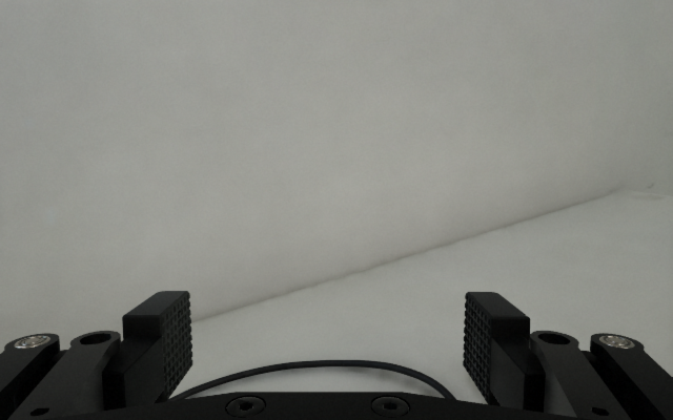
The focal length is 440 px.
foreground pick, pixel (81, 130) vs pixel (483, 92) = Pixel (81, 130).
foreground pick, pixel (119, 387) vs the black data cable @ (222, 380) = Pixel (119, 387).
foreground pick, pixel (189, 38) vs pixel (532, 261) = Pixel (189, 38).
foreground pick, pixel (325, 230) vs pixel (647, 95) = Pixel (325, 230).
